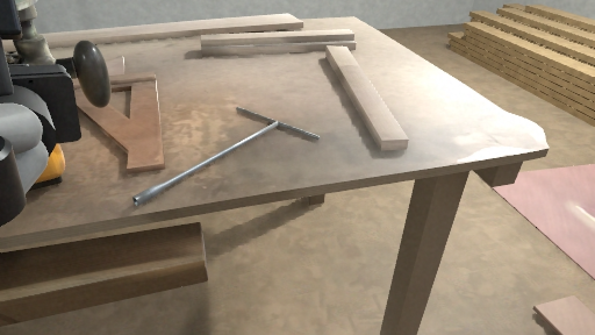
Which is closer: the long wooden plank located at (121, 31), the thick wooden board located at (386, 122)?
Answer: the thick wooden board
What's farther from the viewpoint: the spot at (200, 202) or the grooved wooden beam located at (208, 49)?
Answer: the grooved wooden beam located at (208, 49)
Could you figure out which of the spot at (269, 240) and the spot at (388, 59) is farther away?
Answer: the spot at (269, 240)
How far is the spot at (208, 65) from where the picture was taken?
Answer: 983 mm
